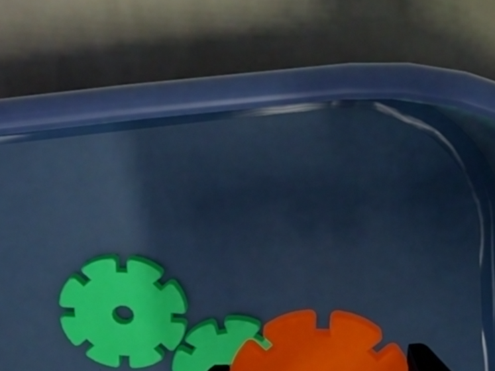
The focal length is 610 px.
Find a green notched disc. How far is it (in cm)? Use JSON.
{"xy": [99, 329], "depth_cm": 16.0}
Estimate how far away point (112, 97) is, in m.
0.08
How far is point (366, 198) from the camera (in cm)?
15.3
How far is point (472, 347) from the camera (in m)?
0.17
